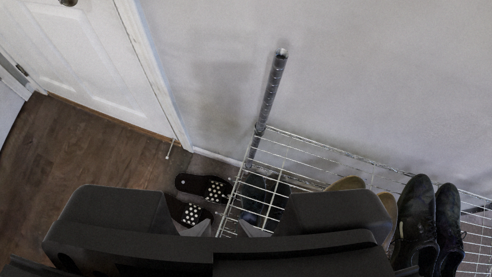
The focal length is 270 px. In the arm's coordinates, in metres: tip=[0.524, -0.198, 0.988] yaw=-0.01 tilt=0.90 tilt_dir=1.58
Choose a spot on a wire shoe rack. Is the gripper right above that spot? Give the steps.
Wire shoe rack: at (280, 55)
Spot straight below the gripper: (227, 227)
Gap right in the image ≈ 0.081 m
Gap up in the image ≈ 0.249 m
Image right, in the arm's axes = (cos(yaw), sin(yaw)) = (cos(-0.01), sin(-0.01)) = (1.000, -0.010)
Image up, in the arm's axes = (-sin(yaw), cos(yaw)) = (0.010, 1.000)
Move = gap right * image right + gap up * image up = 0.081 * (1.000, -0.010) + 0.249 * (0.010, 1.000) = (0.083, 0.248) m
New position = tip + move = (0.524, -0.198) + (0.083, 0.248) = (0.607, 0.050) m
Distance to move = sqrt(0.083^2 + 0.248^2) = 0.262 m
Lined up (within 0.02 m)? 0.262 >= 0.02, so no
